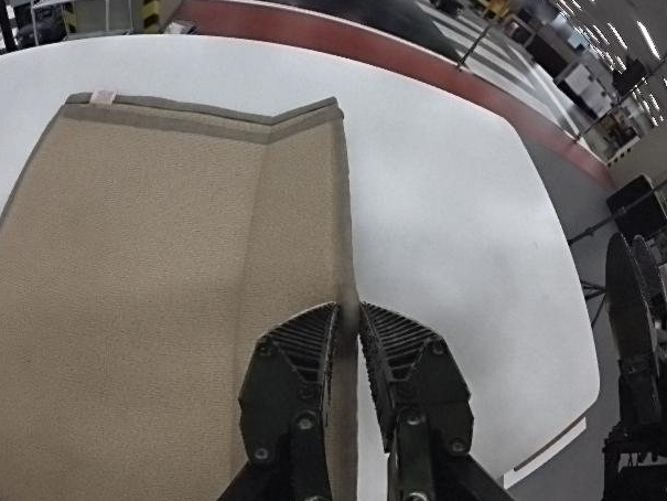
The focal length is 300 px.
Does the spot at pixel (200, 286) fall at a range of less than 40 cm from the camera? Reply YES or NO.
YES.
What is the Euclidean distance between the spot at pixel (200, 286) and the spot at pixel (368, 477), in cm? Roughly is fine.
In the real scene, the spot at pixel (200, 286) and the spot at pixel (368, 477) are separated by 20 cm, point to point.
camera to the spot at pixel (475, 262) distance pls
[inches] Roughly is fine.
The spot at pixel (475, 262) has a depth from the camera of 13 in.
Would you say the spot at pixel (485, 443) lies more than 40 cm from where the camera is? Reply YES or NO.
NO.
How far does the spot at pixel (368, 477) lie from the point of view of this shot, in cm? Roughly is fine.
Along the camera's viewing axis, the spot at pixel (368, 477) is 19 cm out.
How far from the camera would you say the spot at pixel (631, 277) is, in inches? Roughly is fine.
The spot at pixel (631, 277) sits 4 in from the camera.
